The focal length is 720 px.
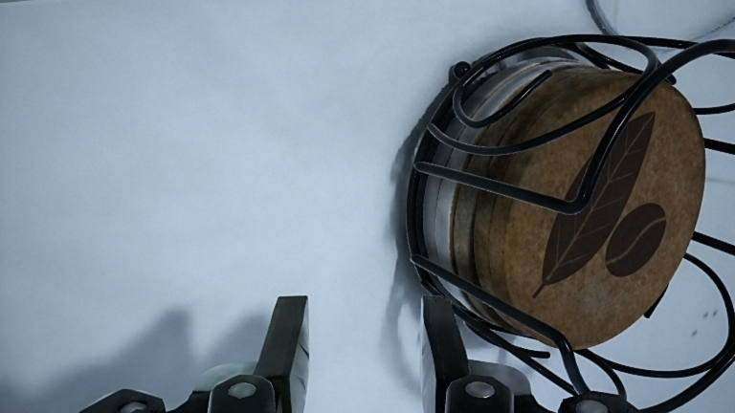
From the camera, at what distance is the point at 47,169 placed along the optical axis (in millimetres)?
194

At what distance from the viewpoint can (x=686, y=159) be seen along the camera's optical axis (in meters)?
0.26

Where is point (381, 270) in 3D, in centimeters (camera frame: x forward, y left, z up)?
(26.4, -0.5, -2.3)

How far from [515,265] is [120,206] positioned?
0.395ft

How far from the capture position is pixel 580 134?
225 millimetres

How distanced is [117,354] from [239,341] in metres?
0.04

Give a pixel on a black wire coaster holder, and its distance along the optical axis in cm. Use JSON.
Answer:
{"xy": [633, 101], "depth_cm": 18.8}

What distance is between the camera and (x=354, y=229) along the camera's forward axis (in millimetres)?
253

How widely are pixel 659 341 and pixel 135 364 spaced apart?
0.27m

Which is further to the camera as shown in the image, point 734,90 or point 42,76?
point 734,90

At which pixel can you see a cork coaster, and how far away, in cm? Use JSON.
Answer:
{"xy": [533, 114], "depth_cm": 22.7}

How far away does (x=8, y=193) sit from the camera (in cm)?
19.0

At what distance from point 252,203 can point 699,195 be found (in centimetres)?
16.5

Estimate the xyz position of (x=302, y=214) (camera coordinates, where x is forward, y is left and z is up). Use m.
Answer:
(0.240, 0.021, -0.003)

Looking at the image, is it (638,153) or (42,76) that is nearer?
(42,76)

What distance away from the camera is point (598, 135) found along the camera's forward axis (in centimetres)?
23.0

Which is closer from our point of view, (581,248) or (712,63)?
(581,248)

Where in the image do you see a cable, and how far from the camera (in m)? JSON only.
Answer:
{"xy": [609, 26], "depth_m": 0.286}

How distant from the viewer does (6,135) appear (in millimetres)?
186

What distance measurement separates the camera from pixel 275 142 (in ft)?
0.74
